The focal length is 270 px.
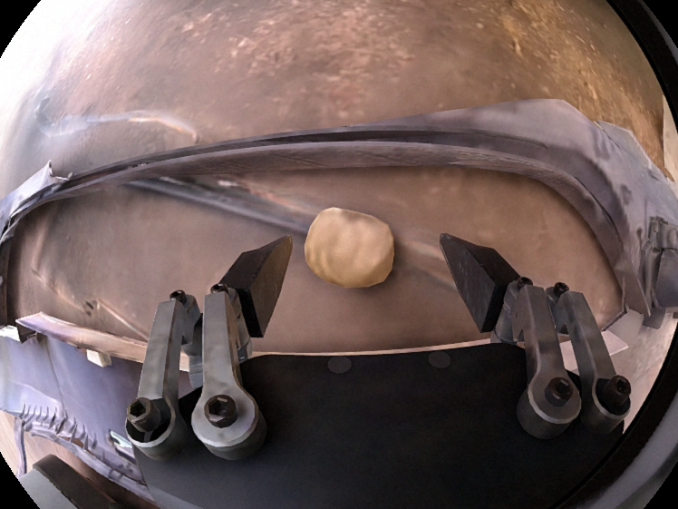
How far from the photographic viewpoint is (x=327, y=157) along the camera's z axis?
0.504 feet

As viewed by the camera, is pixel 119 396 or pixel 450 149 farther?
pixel 119 396

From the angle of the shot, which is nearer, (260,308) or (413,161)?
(260,308)

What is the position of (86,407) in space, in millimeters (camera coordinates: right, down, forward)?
(-298, 180, 183)

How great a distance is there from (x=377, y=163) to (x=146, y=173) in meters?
0.165

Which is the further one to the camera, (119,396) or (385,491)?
(119,396)

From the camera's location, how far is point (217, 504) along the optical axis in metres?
0.024

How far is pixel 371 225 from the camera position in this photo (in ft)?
0.520

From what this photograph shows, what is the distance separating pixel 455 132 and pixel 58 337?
1.139 feet

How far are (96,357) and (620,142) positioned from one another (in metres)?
0.538

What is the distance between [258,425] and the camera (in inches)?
1.29

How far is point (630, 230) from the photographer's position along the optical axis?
12.8 centimetres

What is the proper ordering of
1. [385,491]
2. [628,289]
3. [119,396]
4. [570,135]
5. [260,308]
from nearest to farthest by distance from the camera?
[385,491], [260,308], [570,135], [628,289], [119,396]

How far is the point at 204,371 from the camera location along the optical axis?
40 millimetres

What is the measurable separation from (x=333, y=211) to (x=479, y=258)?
0.301 feet

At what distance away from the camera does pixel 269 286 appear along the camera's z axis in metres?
0.098

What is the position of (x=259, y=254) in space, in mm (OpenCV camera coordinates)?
(-30, 0, 100)

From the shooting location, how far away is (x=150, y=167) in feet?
0.486

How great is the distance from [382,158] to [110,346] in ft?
0.786

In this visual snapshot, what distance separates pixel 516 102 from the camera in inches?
4.66

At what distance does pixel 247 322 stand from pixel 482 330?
80 millimetres

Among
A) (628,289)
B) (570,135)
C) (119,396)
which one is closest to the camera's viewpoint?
(570,135)

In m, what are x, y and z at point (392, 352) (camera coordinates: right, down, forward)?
(0.033, 0.061, 0.161)
